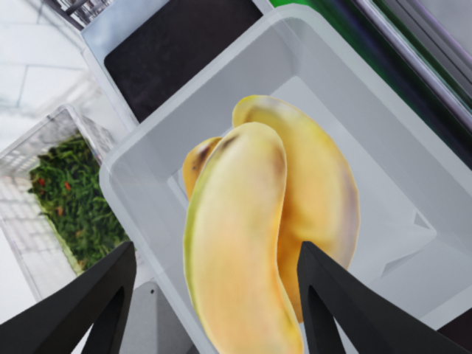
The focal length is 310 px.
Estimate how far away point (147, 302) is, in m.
0.786
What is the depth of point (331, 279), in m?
0.082
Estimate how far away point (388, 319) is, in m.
0.064
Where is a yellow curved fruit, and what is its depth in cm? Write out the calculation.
Location: (237, 268)
Edge pixels: (183, 246), (277, 237)
Apparent span = sqrt((277 - 183)**2 + (246 - 237)**2) = 94 px
Actual span ~ 4.5 cm
Distance = focal length * actual span / apparent span = 310 * 4.5 / 94 = 14.8 cm
